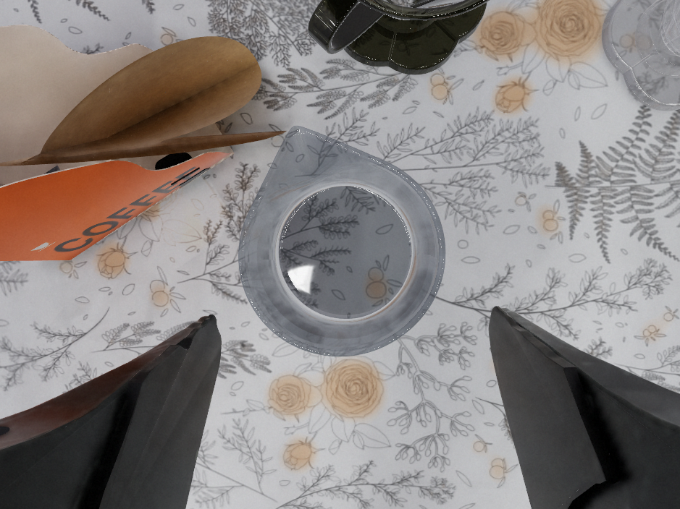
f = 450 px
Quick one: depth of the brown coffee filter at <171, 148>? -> 8.8 inches
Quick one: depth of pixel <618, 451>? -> 3.1 inches
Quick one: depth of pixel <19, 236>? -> 8.5 inches
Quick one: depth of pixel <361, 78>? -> 11.2 inches
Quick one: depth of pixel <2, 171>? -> 10.4 inches
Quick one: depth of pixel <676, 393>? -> 3.1 inches
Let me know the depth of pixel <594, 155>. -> 11.1 inches
